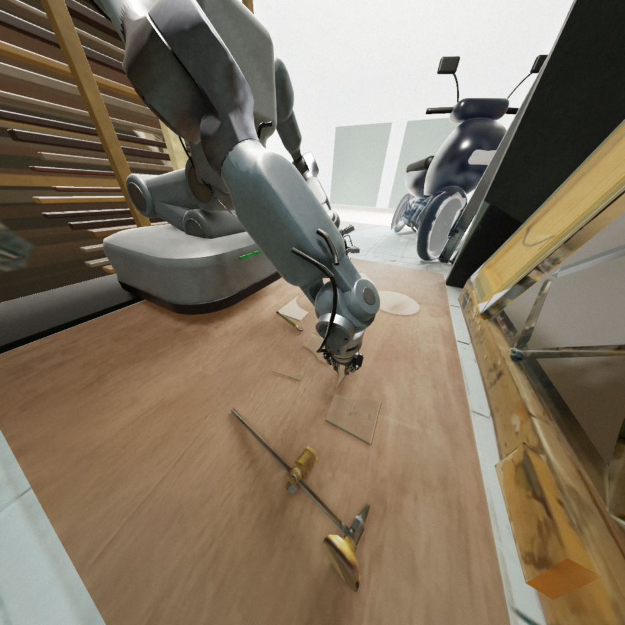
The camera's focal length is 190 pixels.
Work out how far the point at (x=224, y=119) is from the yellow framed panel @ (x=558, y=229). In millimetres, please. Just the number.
883
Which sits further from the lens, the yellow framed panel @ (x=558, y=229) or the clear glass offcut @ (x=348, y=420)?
yellow framed panel
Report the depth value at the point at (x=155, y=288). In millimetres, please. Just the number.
652
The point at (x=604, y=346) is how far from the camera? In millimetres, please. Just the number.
326
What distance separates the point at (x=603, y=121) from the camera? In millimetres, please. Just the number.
679
